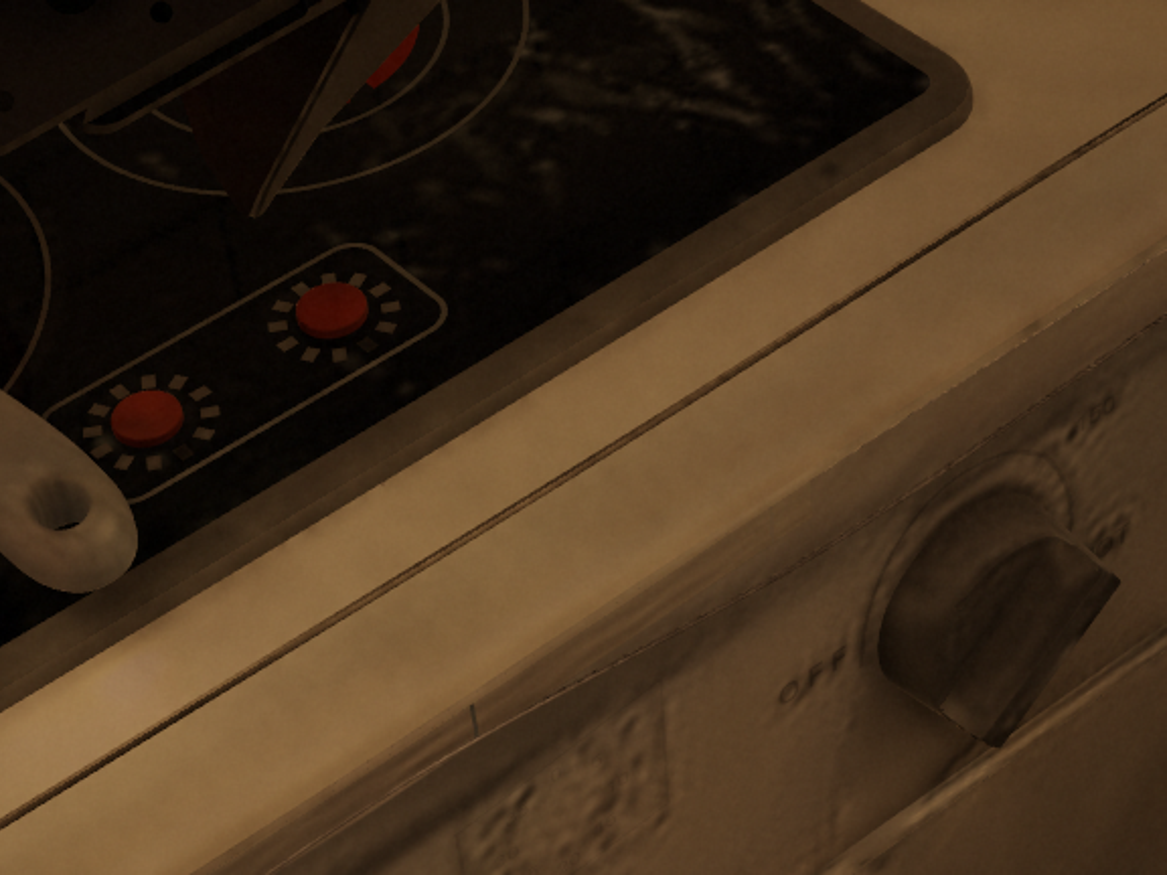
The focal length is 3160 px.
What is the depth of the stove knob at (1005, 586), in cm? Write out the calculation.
Actual size: about 3.8 cm
Edges: (922, 702), (1055, 518)
Apparent size = sqrt((1055 - 922)^2 + (702 - 518)^2) = 227 px
Depth = focal length * actual size / apparent size = 3160 * 3.8 / 227 = 52.9 cm
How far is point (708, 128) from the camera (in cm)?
54.0
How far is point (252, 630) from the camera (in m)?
0.476
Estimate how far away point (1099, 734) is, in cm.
59.2
